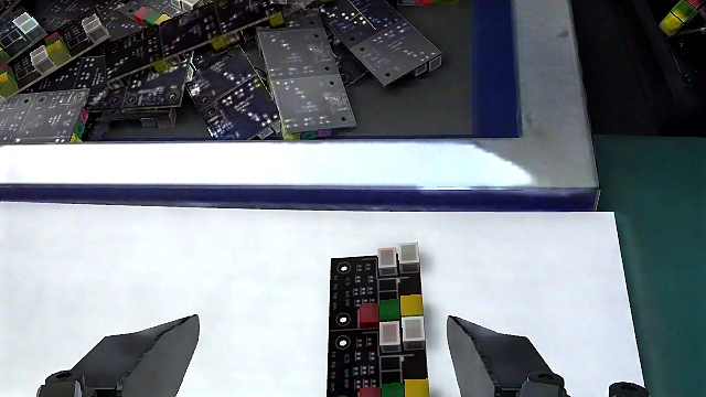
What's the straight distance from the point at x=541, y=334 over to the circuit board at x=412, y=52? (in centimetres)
17.8cm

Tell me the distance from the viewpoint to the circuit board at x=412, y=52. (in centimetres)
35.8cm

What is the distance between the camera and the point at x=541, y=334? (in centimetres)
24.8cm

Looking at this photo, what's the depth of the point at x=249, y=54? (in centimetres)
36.9cm

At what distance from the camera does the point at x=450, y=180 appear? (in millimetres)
285mm

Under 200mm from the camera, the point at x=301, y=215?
No

